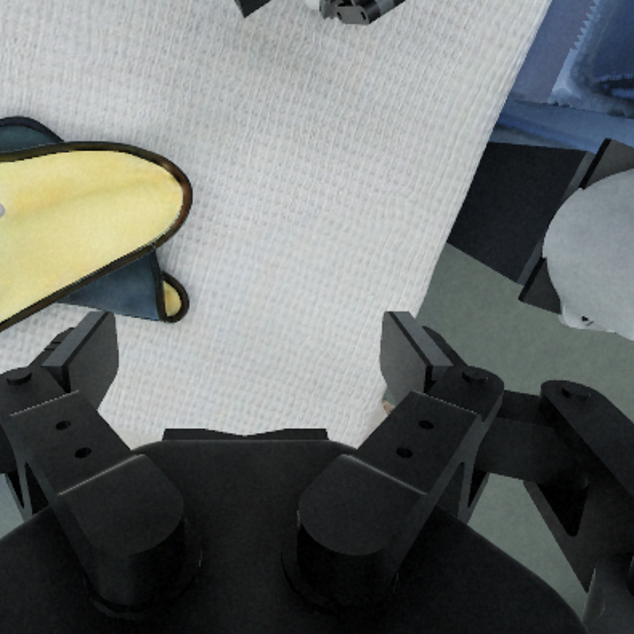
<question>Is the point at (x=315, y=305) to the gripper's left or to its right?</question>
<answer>right</answer>
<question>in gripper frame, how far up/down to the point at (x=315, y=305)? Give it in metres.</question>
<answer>0.109 down</answer>
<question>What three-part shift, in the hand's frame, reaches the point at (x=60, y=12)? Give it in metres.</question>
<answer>0.158 left, then 0.156 up, then 0.278 forward</answer>
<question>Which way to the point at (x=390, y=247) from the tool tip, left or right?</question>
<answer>right</answer>
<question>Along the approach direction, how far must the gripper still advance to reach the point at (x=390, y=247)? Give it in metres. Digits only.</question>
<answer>0.292</answer>
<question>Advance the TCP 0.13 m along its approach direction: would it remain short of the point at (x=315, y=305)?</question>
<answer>yes</answer>
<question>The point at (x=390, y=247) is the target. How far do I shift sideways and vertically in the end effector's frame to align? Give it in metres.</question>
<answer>0.135 right, then 0.049 down</answer>
